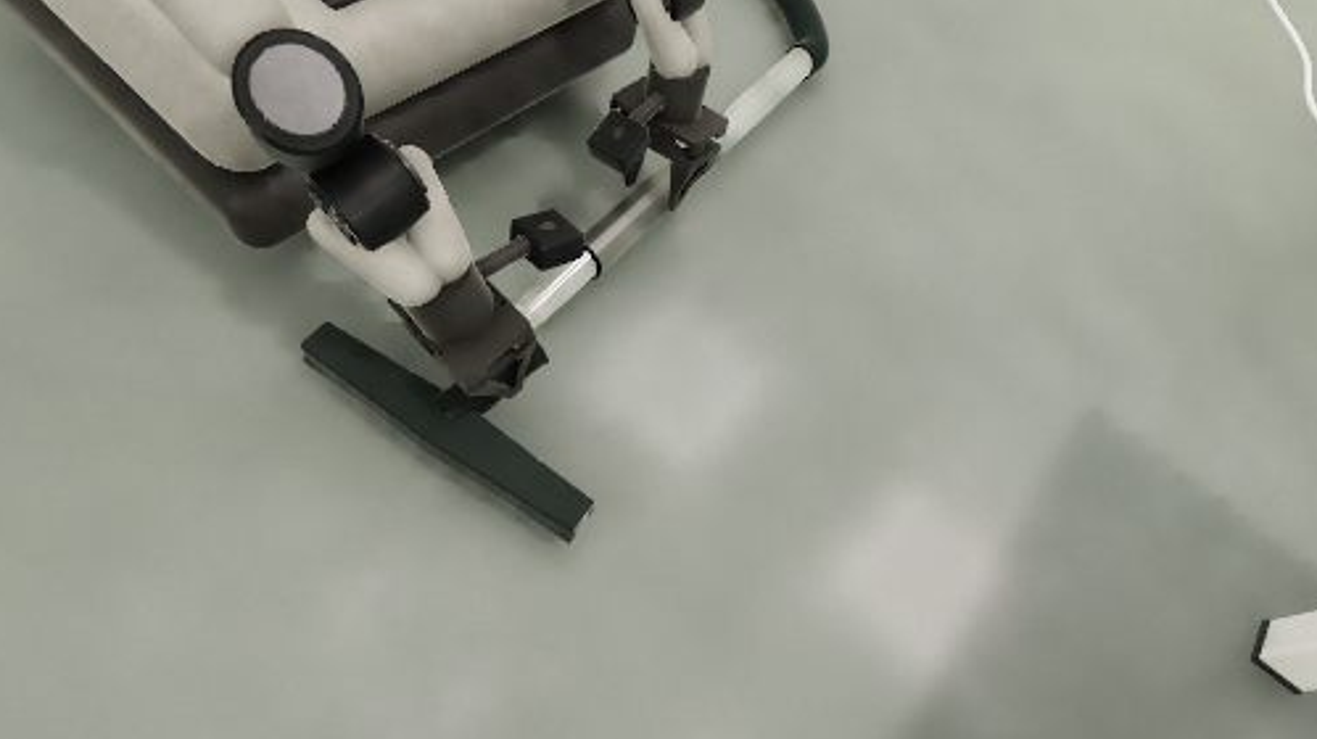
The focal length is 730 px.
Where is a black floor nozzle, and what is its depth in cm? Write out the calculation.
Position in the image: (402, 399)
Opposite edges: (315, 329), (593, 508)
Size in the image = √((593 - 315)² + (508 - 329)²) = 331 px
True size ≈ 27.5 cm
Depth = focal length · true size / size in the image = 730 · 27.5 / 331 = 60.6 cm
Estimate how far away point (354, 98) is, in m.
0.396
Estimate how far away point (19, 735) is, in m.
0.494
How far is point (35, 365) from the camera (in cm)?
60.0
